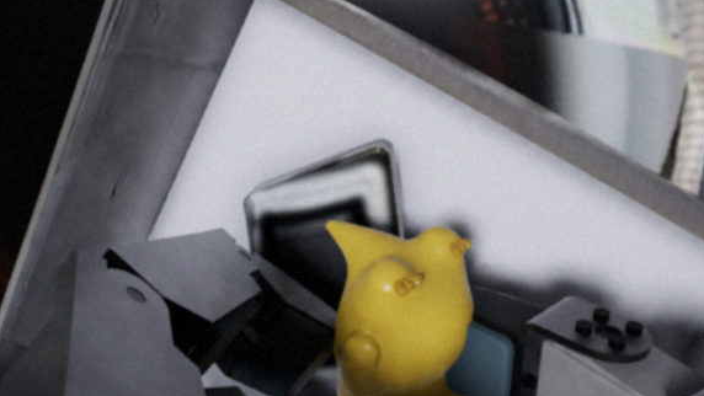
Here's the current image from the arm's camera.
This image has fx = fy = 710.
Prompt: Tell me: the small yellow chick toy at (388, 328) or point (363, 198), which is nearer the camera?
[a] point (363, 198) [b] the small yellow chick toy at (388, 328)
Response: [b]

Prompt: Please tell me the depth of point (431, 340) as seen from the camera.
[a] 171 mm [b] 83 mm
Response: [a]

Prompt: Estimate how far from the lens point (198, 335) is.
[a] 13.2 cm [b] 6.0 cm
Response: [a]

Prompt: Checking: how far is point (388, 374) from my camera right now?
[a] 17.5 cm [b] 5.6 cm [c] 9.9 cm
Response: [a]

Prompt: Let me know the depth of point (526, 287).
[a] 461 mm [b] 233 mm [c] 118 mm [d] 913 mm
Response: [b]

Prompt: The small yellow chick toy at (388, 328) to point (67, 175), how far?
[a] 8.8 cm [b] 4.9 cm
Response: [a]

